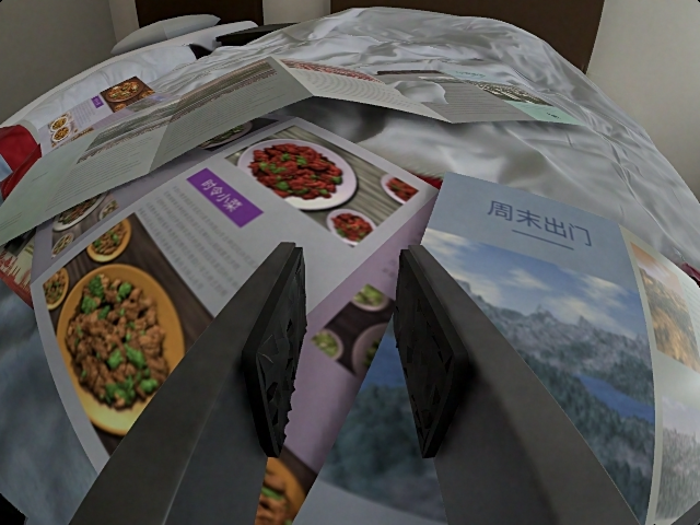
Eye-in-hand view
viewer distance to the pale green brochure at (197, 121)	20 cm
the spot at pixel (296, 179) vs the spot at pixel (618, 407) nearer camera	The spot at pixel (618, 407)
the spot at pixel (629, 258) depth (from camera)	12 cm
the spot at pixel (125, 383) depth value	9 cm
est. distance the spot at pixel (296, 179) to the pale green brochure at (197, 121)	12 cm
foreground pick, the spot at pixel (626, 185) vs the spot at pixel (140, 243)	The spot at pixel (140, 243)
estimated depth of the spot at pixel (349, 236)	14 cm
